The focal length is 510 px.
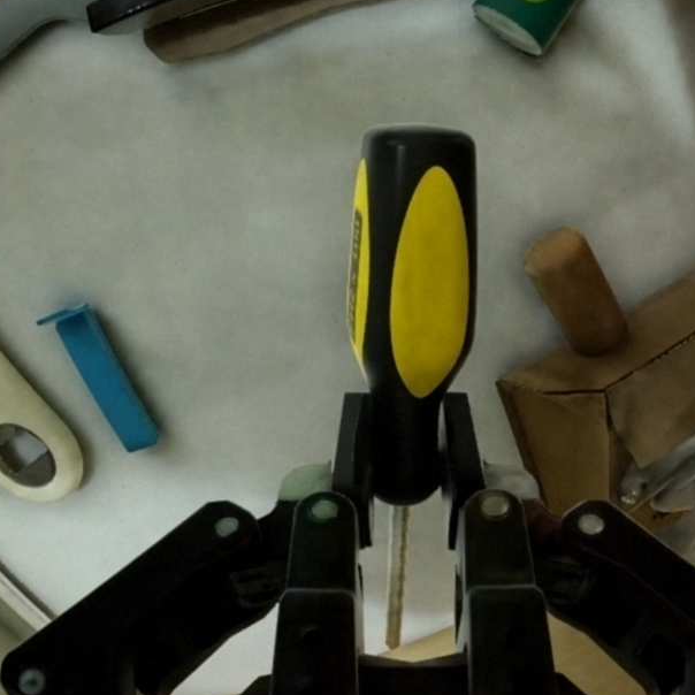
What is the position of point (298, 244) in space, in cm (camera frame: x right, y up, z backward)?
(-1.6, 3.3, -15.9)

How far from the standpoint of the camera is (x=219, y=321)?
16.7 centimetres

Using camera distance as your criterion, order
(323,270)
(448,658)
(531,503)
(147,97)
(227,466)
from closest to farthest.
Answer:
1. (448,658)
2. (531,503)
3. (147,97)
4. (323,270)
5. (227,466)

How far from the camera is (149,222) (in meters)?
0.150

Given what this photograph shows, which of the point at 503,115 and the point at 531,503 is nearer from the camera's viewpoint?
the point at 531,503

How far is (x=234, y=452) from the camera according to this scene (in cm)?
19.1

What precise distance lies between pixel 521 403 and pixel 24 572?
0.836 ft

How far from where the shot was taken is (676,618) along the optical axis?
0.212ft

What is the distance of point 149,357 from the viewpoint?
17.0cm

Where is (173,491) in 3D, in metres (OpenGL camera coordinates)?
(-0.071, -0.060, -0.196)

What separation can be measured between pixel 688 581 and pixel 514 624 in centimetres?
3.4

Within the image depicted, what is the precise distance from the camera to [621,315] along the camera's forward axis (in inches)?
6.41

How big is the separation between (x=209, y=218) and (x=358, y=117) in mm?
56

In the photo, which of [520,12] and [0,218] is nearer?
[520,12]

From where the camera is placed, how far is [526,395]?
18.7 centimetres

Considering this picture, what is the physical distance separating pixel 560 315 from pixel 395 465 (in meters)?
0.081

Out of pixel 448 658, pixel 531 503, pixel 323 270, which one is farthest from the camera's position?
pixel 323 270

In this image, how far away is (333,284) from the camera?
16.7 cm

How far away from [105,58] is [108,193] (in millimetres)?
43

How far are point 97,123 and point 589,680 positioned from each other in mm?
310

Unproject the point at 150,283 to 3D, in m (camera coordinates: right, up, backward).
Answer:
(-0.065, 0.019, -0.159)

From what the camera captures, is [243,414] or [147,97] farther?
[243,414]

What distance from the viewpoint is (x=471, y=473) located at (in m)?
0.104
